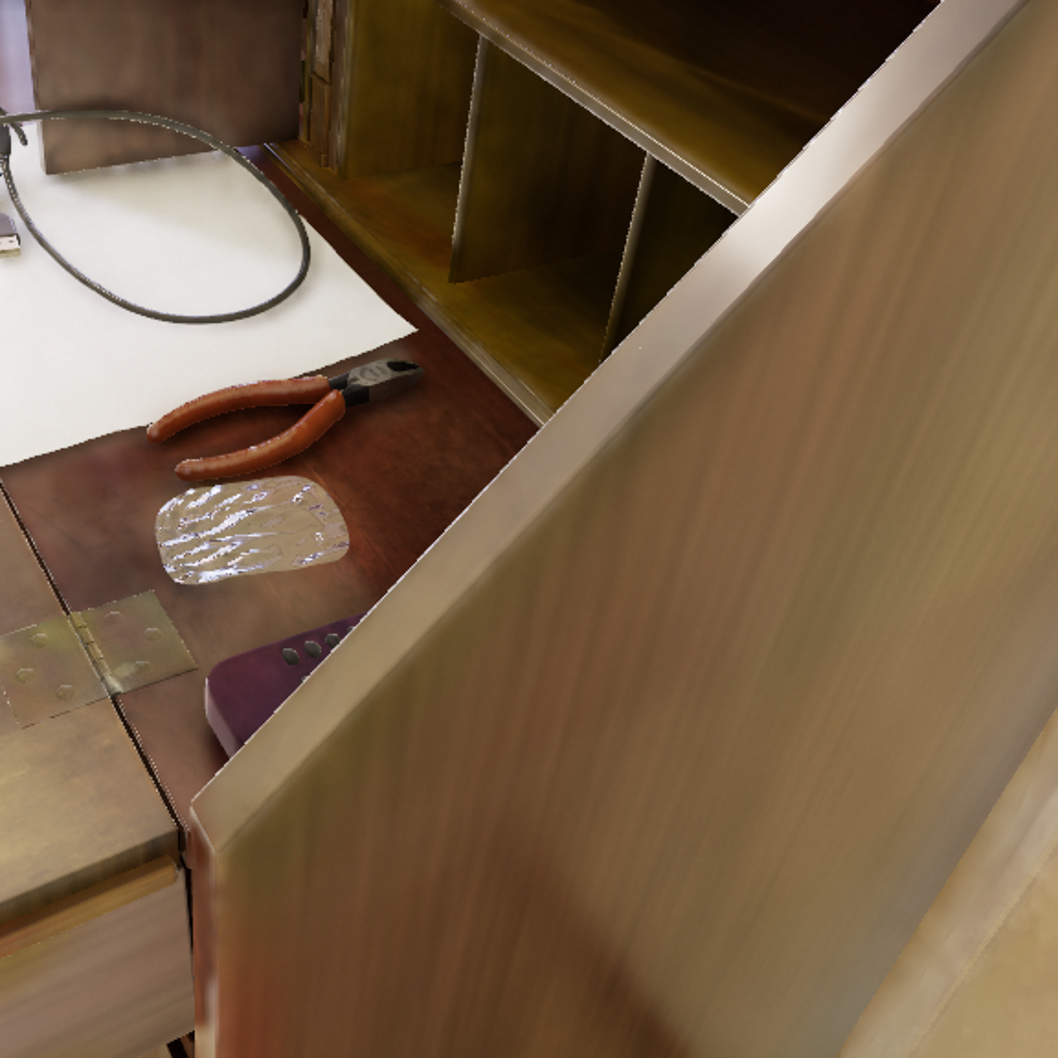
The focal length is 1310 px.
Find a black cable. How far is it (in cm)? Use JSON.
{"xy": [6, 236], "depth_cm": 62.8}
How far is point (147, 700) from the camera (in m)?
0.43
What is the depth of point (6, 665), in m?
0.44
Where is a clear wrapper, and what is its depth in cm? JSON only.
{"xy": [193, 542], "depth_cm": 49.0}
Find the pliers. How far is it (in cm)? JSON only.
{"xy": [344, 397], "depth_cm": 55.8}
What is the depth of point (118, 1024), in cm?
45.0
